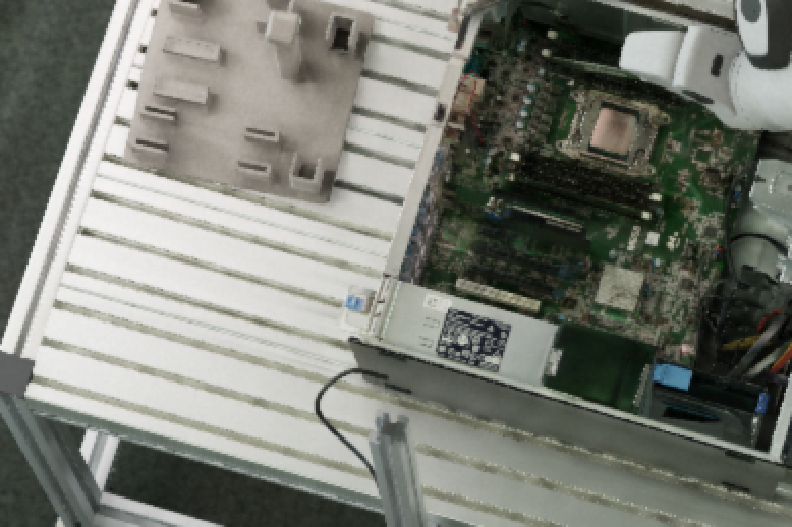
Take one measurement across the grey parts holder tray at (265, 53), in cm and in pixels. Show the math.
Physical span: about 22.0 cm
Edge pixels: (142, 63), (352, 110)
Apparent span = sqrt((352 - 142)^2 + (110 - 63)^2) = 215 px
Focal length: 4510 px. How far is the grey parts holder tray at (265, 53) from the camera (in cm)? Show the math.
Distance from the camera = focal length * physical span / apparent span = 4510 * 22.0 / 215 = 461.5 cm
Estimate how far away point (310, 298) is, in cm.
453.7
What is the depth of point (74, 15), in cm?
544.0
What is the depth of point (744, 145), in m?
4.55
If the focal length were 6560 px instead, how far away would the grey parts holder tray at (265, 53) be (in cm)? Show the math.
Distance from the camera = focal length * physical span / apparent span = 6560 * 22.0 / 215 = 671.3 cm
